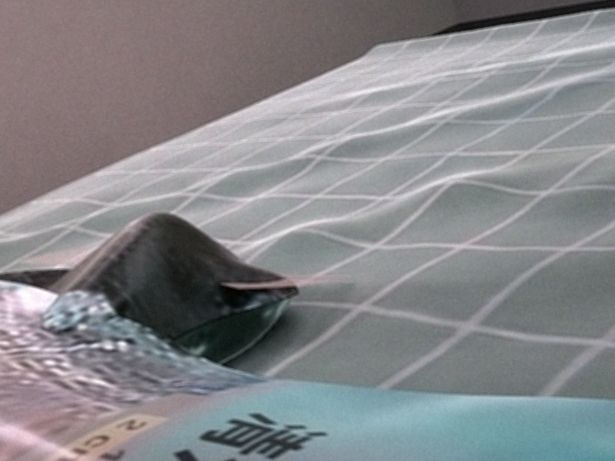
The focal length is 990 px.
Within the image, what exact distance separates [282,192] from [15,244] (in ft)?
0.444

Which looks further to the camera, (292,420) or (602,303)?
(602,303)

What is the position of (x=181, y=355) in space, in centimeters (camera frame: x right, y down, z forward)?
(-3.0, 3.0, 23.4)

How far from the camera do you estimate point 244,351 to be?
28.3cm

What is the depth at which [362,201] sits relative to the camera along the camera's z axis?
405mm

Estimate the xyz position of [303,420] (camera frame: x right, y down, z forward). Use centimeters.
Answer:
(-0.1, 3.6, 18.6)

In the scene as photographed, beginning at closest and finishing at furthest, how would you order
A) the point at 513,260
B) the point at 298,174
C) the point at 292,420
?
the point at 292,420, the point at 513,260, the point at 298,174

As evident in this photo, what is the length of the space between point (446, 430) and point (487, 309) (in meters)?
0.096

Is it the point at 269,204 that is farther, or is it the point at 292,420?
the point at 269,204

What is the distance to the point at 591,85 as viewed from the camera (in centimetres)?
47.3

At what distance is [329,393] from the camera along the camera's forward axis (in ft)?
0.675

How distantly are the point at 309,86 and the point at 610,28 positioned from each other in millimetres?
217

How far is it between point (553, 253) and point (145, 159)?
38.8 cm

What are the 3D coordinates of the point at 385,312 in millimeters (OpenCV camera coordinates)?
(22, 23, 280)

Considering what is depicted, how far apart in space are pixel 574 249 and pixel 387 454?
0.451ft

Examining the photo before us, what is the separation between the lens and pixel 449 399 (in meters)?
0.193

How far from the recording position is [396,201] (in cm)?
38.7

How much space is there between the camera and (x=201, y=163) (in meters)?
0.573

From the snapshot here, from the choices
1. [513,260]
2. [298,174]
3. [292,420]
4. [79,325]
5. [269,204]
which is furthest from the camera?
[298,174]

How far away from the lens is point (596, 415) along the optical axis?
0.582ft

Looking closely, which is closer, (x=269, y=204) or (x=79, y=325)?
(x=79, y=325)

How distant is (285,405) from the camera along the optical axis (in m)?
0.195

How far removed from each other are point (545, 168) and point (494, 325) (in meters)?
0.131
